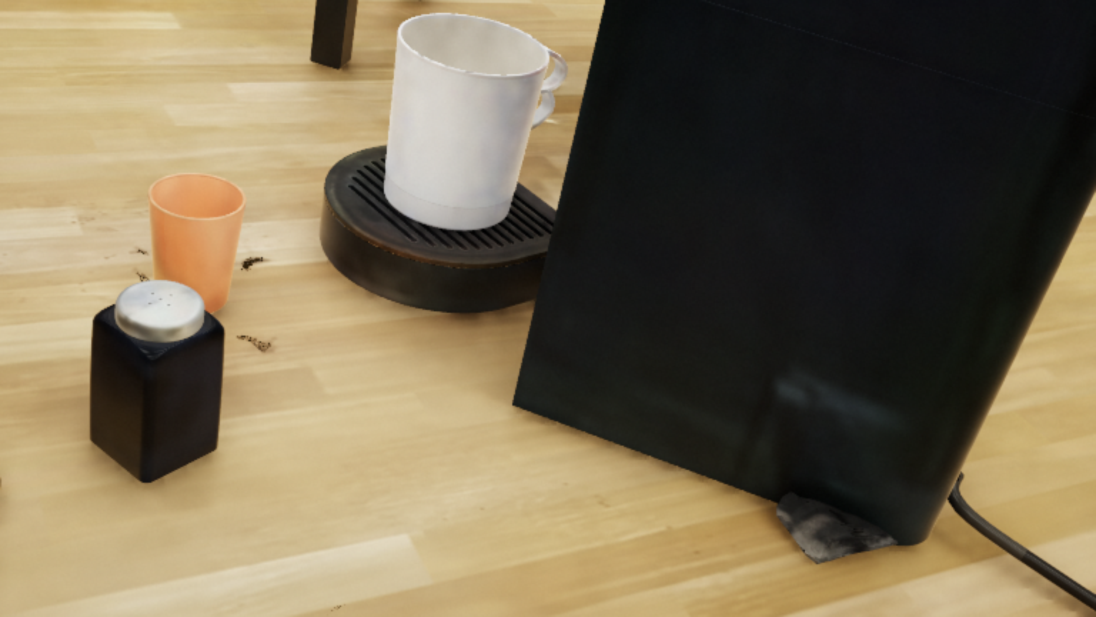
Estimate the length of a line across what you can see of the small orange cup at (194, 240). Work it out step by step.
Real size ~ 3.7 cm
Edges: (150, 232), (236, 249)
Size in pixels = sqrt((236 - 150)**2 + (249 - 232)**2) = 88 px
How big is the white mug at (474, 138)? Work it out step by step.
Real size ~ 10.6 cm
Edges: (466, 229), (485, 18)
Size in pixels = sqrt((485 - 466)**2 + (229 - 18)**2) = 212 px
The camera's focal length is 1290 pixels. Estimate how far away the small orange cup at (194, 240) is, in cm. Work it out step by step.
Depth = focal length * real size / size in pixels = 1290 * 3.7 / 88 = 54.2 cm
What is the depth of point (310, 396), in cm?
54.2
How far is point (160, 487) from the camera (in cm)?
47.9
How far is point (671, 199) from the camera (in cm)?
48.9
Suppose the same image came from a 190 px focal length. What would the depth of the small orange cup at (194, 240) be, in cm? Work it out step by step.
Depth = focal length * real size / size in pixels = 190 * 3.7 / 88 = 8.0 cm
